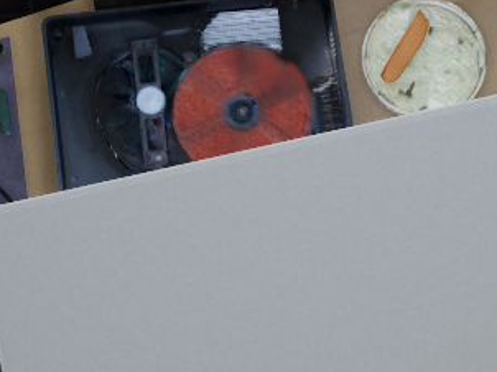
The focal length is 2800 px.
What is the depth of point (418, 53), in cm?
338.2
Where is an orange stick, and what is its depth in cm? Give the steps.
Pixel: (397, 56)
Edge pixels: (386, 82), (426, 17)
Span in the image = √((426 - 386)² + (82 - 17)²) = 76 px
True span ≈ 9.2 cm
Depth = focal length · true span / span in the image = 2800 · 9.2 / 76 = 338.9 cm
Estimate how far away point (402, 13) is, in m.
3.390
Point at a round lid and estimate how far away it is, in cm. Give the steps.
Pixel: (458, 46)
Edge pixels: (362, 66), (483, 39)
Span in the image = √((483 - 362)² + (66 - 39)²) = 124 px
True span ≈ 15.1 cm
Depth = focal length · true span / span in the image = 2800 · 15.1 / 124 = 341.0 cm
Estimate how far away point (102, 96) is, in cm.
328.2
